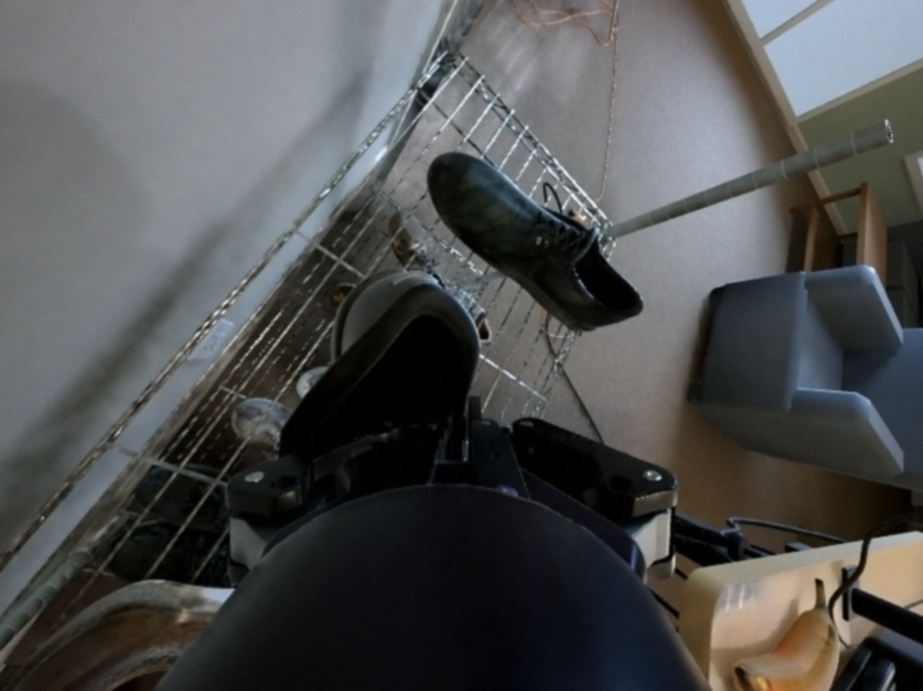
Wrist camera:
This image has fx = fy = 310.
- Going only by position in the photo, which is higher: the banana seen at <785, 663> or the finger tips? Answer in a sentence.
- The finger tips are higher in the photo.
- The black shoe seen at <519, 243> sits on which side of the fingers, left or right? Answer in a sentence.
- Measured against the claw, the black shoe seen at <519, 243> lies right.
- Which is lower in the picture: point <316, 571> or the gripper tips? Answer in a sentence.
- In the picture, point <316, 571> appears lower than the gripper tips.
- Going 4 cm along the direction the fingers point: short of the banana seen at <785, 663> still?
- Yes.
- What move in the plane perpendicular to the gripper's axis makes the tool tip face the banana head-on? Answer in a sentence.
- In the plane at right angles to the fingers, the tool must move to align with the banana by 26.2 cm to the right and 23.1 cm down.
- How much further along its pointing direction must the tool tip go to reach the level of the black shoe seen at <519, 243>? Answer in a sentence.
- The axial distance from the jaws to the black shoe seen at <519, 243> is 19.6 cm.
